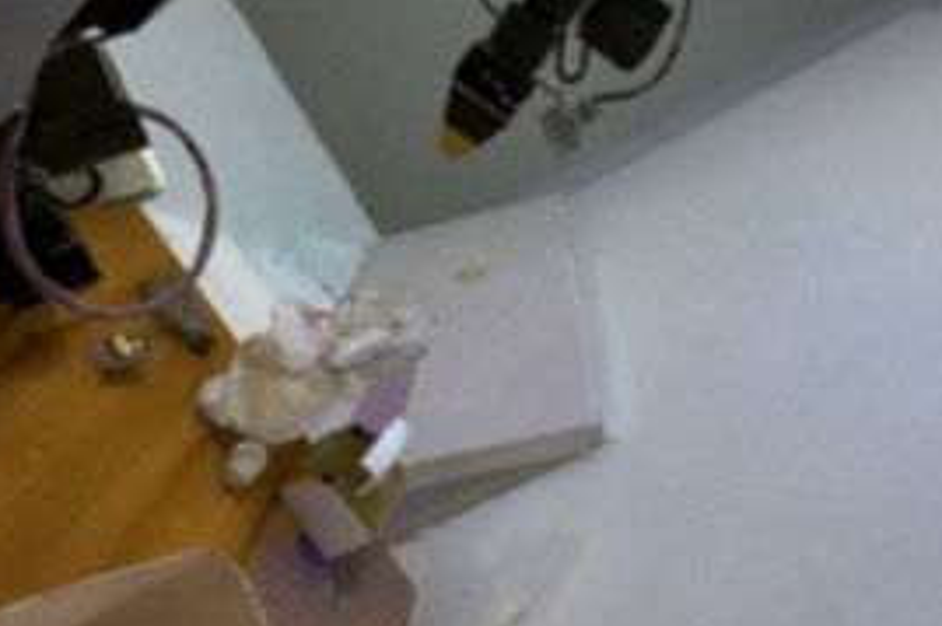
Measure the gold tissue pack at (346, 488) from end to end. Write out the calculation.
Actual size: about 11.4 cm
Opposite edges: (298, 519), (398, 457)
Apparent size = sqrt((398 - 298)^2 + (519 - 457)^2) = 118 px
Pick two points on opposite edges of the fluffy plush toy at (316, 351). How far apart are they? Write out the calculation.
Actual size: about 21.6 cm
Opposite edges: (217, 423), (412, 283)
Apparent size = sqrt((412 - 217)^2 + (423 - 283)^2) = 240 px
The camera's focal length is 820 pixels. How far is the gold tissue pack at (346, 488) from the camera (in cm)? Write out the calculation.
Distance from the camera = focal length * actual size / apparent size = 820 * 11.4 / 118 = 79.2 cm
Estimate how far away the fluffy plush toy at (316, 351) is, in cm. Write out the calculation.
Distance from the camera = focal length * actual size / apparent size = 820 * 21.6 / 240 = 73.8 cm
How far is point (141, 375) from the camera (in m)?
0.69
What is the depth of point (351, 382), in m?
0.76
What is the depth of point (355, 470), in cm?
82.5
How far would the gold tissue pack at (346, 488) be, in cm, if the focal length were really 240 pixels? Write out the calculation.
Distance from the camera = focal length * actual size / apparent size = 240 * 11.4 / 118 = 23.2 cm
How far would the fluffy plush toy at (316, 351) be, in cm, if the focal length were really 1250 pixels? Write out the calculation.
Distance from the camera = focal length * actual size / apparent size = 1250 * 21.6 / 240 = 112.5 cm
